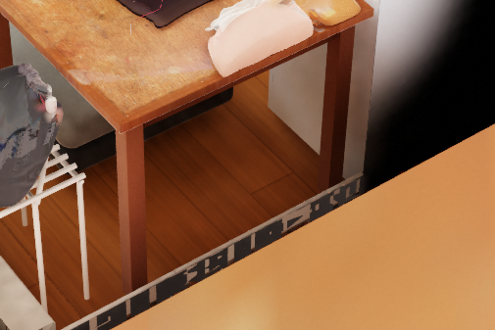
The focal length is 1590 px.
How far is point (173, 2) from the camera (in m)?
3.393
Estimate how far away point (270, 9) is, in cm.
327.5
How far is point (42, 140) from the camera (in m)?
3.192
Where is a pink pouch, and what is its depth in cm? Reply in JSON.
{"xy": [269, 35], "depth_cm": 324.8}
